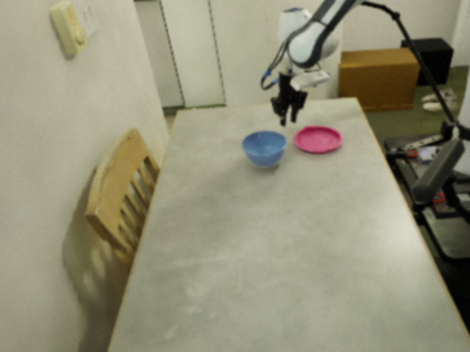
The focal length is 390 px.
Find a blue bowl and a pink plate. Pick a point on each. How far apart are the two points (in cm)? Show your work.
Blue bowl: at (256, 150), depth ≈ 134.5 cm
Pink plate: at (332, 137), depth ≈ 141.6 cm
Offset across the image ≈ 27.4 cm
Depth offset = 141.6 - 134.5 = 7.1 cm
Distance = √(offset across the image² + depth offset²) = √(27.4² + 7.1²) = 28.3 cm
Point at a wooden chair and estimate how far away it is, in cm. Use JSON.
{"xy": [108, 189], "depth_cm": 105.9}
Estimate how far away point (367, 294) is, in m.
0.897
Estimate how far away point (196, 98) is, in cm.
302.2
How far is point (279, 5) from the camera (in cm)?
263.3
